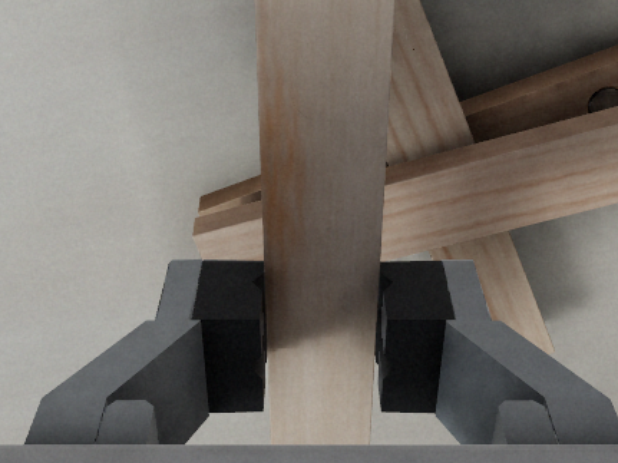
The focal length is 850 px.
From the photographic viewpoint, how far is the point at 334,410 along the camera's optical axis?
144 millimetres

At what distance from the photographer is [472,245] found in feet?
0.599

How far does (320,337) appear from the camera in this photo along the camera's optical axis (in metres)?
0.135

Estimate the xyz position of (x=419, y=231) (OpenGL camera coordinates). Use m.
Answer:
(0.022, 0.000, -0.171)

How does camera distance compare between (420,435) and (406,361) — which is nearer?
(406,361)

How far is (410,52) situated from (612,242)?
78mm

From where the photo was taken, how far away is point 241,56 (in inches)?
6.85

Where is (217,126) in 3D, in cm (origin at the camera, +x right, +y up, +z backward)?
(-2.0, 2.2, -18.2)

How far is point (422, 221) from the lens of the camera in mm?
169

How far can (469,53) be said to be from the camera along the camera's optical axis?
175mm

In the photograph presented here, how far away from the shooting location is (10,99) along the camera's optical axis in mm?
177

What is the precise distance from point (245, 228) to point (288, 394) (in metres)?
0.040

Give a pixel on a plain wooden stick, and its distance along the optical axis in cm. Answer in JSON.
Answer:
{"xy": [310, 40], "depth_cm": 10.8}

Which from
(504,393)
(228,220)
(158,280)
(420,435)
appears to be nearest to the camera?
(504,393)

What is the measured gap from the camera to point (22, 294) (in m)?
0.204

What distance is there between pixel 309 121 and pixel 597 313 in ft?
0.419

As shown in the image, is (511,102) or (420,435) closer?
(511,102)

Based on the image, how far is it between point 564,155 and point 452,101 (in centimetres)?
2.4
